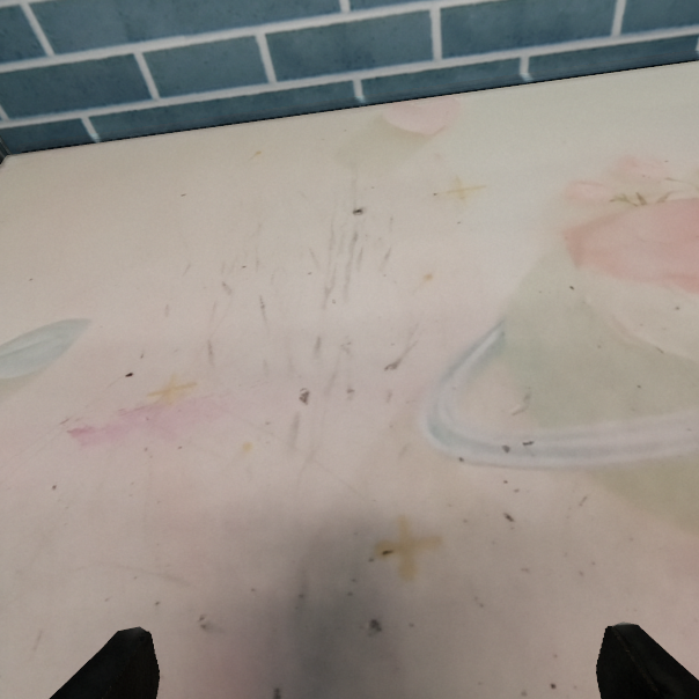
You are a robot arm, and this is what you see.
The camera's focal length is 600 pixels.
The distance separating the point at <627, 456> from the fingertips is 16.0 cm.
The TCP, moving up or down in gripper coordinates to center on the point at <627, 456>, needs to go 4.6 cm down.
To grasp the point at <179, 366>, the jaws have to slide left.
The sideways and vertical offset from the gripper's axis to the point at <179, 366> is 9.3 cm left and 4.3 cm down.
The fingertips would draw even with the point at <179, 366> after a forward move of 19.0 cm.
